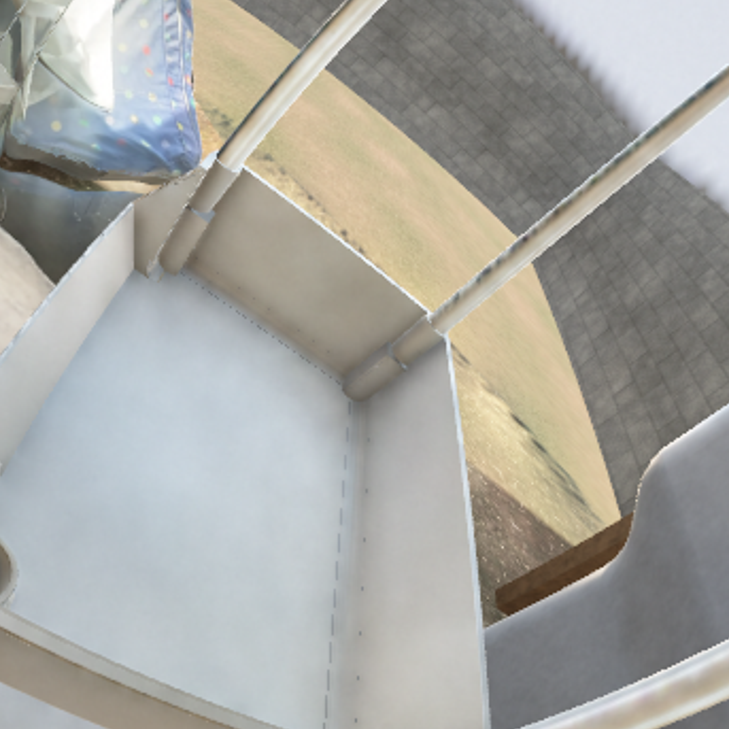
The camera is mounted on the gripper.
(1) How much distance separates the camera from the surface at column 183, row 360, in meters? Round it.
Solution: 0.29
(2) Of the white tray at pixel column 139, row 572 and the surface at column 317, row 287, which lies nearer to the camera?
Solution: white tray at pixel column 139, row 572
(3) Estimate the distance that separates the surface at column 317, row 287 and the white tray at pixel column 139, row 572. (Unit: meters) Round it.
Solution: 0.20
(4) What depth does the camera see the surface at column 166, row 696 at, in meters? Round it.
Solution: 0.11
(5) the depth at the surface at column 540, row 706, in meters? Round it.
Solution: 0.28
